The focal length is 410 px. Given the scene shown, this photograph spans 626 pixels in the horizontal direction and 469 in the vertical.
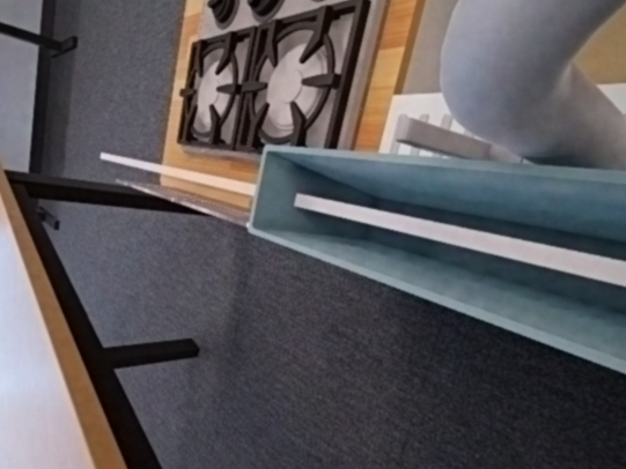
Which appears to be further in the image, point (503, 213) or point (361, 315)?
point (361, 315)

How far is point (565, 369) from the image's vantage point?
0.743m

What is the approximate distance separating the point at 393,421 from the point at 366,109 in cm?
75.6

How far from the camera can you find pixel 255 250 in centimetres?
124.4

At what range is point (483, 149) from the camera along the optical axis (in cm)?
24.4

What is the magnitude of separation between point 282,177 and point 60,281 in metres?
0.450

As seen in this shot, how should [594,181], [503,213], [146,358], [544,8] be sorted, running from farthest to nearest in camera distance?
[146,358], [503,213], [594,181], [544,8]

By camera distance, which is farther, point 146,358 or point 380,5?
point 146,358

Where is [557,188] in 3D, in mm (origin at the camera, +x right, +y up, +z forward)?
(74, 14, 153)

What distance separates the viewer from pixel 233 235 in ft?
4.331

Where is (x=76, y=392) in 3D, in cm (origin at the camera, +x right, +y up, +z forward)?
(-21.4, -14.3, 31.9)

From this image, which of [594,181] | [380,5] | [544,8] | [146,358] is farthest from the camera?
[146,358]

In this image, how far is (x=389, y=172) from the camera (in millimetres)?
201

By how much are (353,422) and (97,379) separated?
73.1 cm

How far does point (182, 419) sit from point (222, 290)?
0.576 metres

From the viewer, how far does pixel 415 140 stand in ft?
0.701

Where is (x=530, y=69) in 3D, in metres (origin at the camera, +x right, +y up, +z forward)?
(0.041, 0.033, 0.097)

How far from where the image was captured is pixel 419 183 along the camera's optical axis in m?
0.207

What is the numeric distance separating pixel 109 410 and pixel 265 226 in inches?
10.66

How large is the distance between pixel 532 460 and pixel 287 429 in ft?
1.904

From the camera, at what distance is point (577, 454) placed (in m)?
0.722

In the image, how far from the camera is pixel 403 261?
0.231 metres
